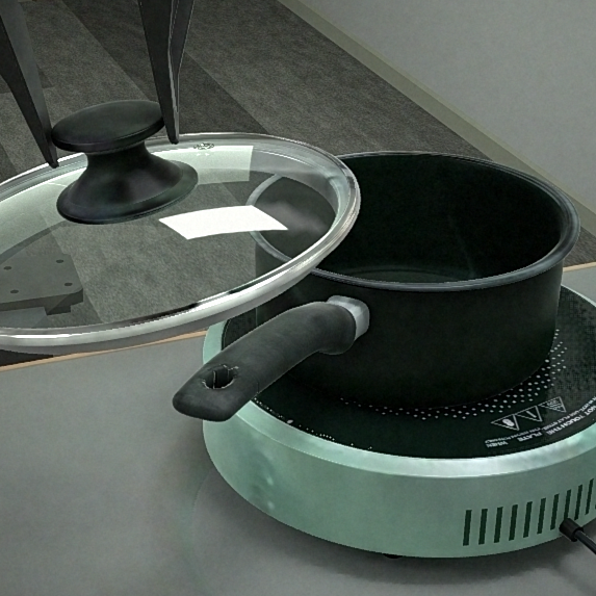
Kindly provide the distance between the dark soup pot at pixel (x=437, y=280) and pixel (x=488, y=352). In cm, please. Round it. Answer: 15
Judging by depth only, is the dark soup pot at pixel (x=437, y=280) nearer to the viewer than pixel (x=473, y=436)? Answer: no
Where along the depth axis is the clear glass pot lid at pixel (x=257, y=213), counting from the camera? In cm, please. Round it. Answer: 55
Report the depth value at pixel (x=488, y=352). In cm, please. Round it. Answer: 74
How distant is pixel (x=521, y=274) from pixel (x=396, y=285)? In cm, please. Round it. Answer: 7
